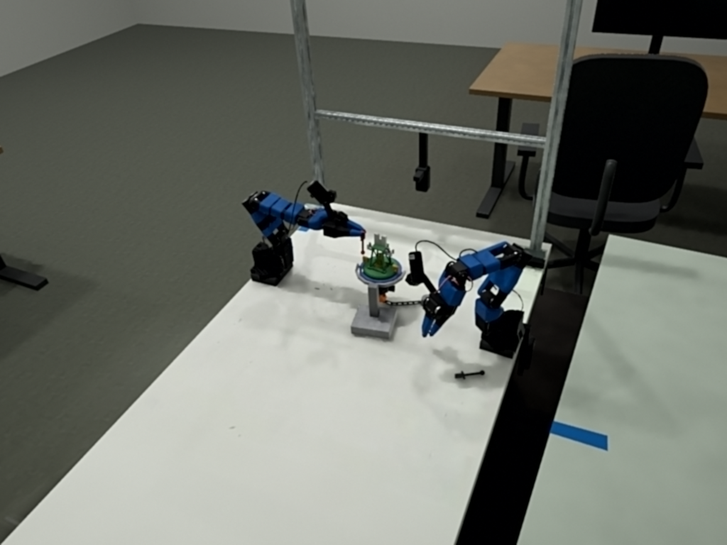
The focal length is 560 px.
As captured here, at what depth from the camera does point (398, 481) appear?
1.05 metres

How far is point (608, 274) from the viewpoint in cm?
149.0

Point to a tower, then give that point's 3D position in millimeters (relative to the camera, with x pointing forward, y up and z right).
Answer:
[380,243], at (1328, 68, 40)

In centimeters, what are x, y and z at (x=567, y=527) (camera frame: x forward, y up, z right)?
(96.6, -44.0, 35.2)

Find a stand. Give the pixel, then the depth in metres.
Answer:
[378, 316], 1.375 metres

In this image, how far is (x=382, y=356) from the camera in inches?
51.46

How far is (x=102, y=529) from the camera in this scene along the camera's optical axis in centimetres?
101.5

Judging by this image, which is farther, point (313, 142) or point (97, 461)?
point (313, 142)

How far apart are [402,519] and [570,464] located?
0.34 metres

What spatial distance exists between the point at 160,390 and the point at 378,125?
88.6cm

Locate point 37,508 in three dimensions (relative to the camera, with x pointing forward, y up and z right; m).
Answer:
(1.054, -0.444, -0.612)

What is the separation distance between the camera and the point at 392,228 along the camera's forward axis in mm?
1725

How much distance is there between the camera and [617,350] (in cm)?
127.9

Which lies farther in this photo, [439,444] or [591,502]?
[439,444]

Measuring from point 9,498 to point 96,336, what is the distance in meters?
0.78

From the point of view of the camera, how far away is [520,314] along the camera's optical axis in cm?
126.3

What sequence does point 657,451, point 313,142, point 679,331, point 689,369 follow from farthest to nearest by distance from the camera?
point 313,142 → point 679,331 → point 689,369 → point 657,451

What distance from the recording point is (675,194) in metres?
2.21

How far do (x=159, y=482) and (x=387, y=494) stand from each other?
44.0 cm
